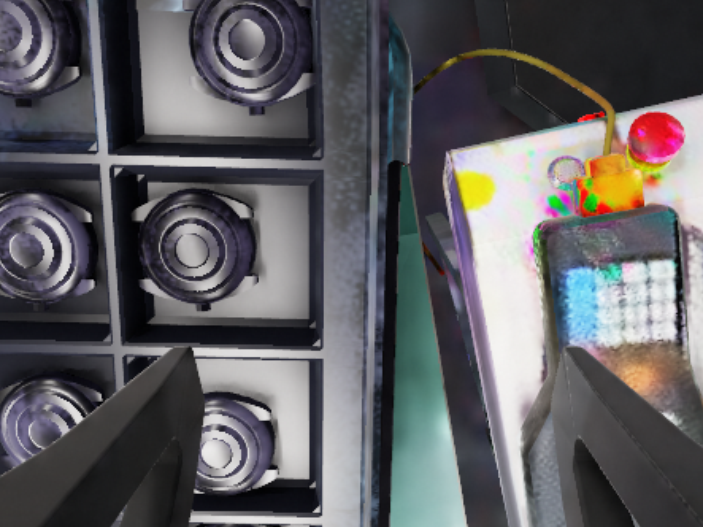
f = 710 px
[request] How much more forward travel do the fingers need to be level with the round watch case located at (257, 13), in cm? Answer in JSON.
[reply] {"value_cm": 14.5}
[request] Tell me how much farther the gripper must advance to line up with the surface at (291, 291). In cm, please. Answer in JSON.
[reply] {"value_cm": 11.8}
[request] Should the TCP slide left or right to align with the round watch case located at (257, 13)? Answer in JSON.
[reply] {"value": "left"}
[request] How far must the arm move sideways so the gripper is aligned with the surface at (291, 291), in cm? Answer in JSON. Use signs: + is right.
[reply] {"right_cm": -3.2}
